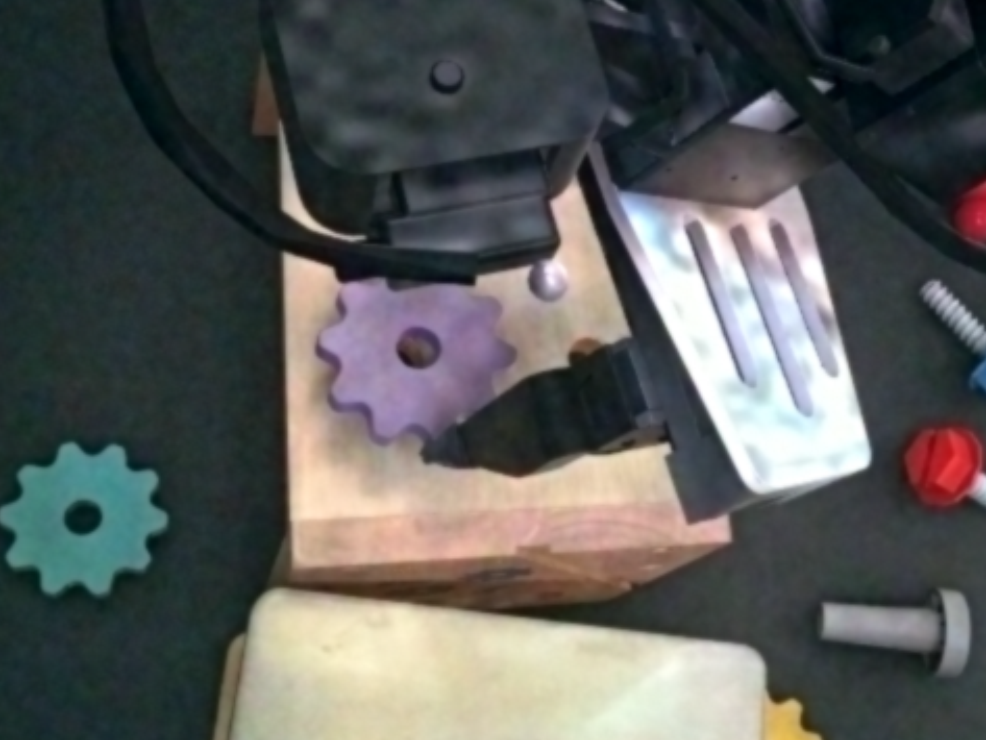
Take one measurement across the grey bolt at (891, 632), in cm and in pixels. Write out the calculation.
Physical size ~ 5.8 cm
Endpoints: (817, 632), (971, 632)
Size in the image = 971 - 817 = 154 px
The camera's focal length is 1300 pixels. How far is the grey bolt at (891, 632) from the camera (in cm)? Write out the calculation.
Distance = focal length * physical size / size in the image = 1300 * 5.8 / 154 = 49.0 cm
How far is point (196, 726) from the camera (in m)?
0.436
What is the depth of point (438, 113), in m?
0.192
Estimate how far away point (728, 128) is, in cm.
23.8
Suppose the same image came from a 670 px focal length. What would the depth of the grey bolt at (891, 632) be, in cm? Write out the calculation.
Distance = focal length * physical size / size in the image = 670 * 5.8 / 154 = 25.2 cm
